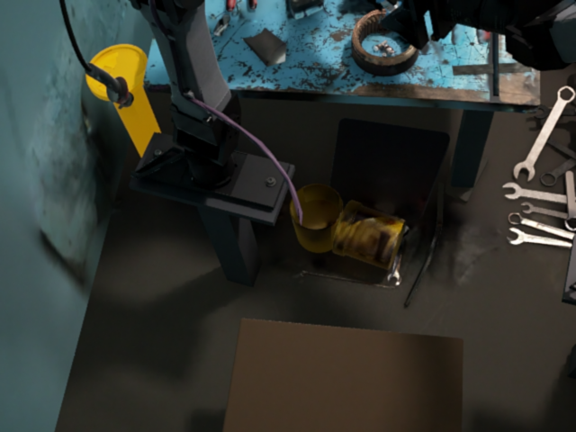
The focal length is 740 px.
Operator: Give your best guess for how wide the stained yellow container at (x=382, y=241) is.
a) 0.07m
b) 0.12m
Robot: b) 0.12m
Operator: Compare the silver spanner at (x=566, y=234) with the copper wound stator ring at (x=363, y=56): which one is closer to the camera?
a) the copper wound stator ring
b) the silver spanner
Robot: a) the copper wound stator ring
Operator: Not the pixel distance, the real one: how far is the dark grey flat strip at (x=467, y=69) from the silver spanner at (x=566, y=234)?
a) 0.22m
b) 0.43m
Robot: b) 0.43m
